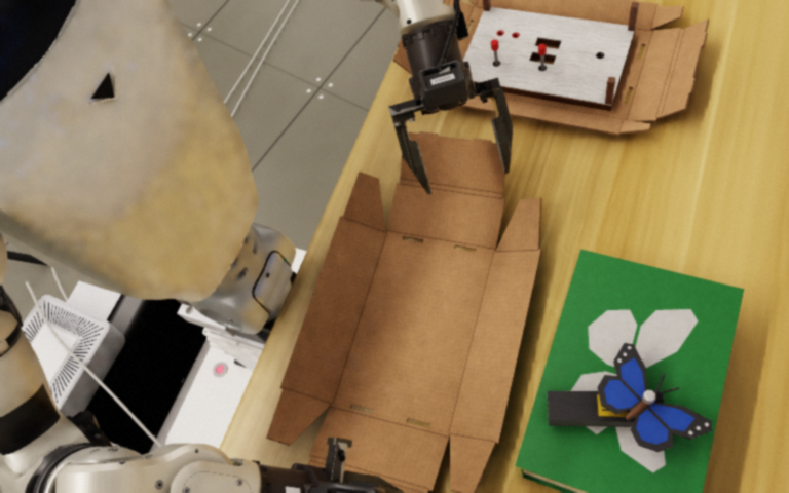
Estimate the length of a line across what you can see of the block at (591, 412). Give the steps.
Physical span ≈ 3.0 cm
Opposite edges: (591, 391), (591, 426)
Span in pixels = 426 - 391 = 35 px
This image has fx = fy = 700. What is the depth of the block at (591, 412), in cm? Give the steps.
Distance = focal length × physical span / span in pixels = 700 × 3.0 / 35 = 60.0 cm
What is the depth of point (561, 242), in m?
0.763
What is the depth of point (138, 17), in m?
0.498
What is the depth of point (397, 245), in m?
0.799
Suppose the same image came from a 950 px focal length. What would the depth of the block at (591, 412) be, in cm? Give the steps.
Distance = focal length × physical span / span in pixels = 950 × 3.0 / 35 = 81.4 cm
